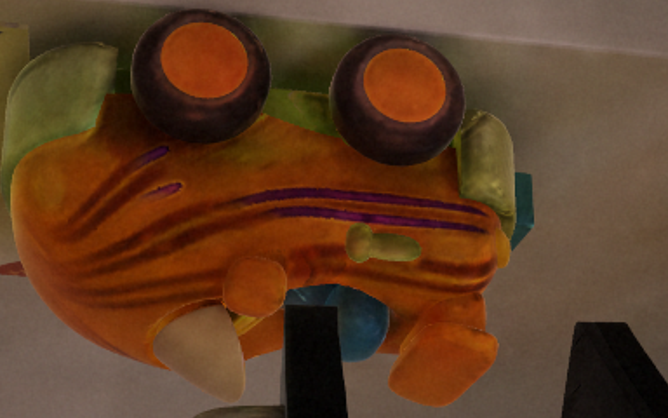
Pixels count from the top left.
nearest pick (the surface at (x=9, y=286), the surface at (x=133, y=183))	the surface at (x=133, y=183)
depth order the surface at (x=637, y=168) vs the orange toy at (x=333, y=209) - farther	the surface at (x=637, y=168)
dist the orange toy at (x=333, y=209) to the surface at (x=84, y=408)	11.9 inches
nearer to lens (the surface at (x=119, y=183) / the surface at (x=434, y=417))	the surface at (x=119, y=183)
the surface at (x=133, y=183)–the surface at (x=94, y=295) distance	1.2 inches
